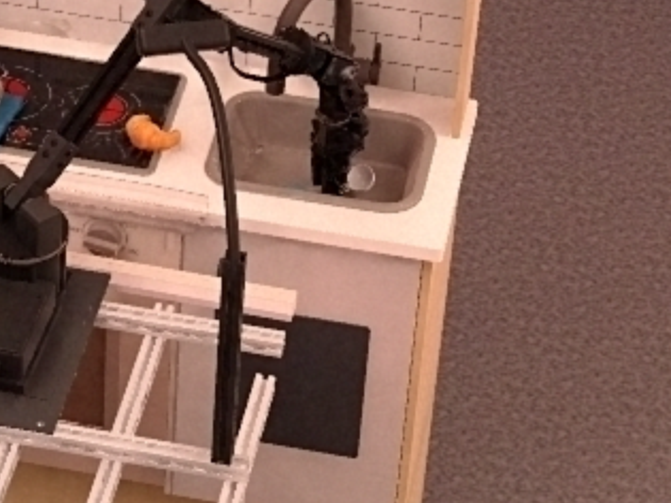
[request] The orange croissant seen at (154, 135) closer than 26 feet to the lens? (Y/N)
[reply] Y
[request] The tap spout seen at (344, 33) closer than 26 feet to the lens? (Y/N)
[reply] Y
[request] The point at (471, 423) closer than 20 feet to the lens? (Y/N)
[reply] Y
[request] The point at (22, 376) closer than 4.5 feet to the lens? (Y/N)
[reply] N
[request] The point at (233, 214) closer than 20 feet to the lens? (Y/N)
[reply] Y
